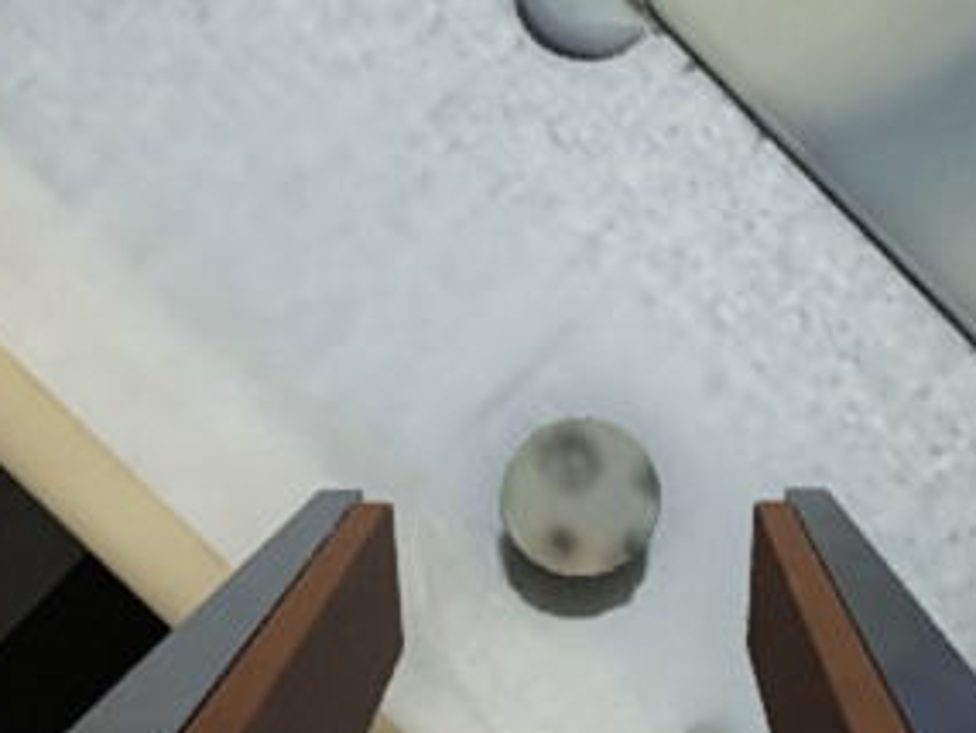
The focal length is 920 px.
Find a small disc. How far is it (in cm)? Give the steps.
Location: (587, 491)
Edges: (580, 414), (580, 578)
Size in the image = 578 - 414 = 164 px
Physical size ≈ 2.0 cm
Distance = focal length × physical size / size in the image = 920 × 2.0 / 164 = 11.2 cm
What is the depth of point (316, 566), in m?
0.068
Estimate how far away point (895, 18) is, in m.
0.119
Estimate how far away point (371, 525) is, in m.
0.075
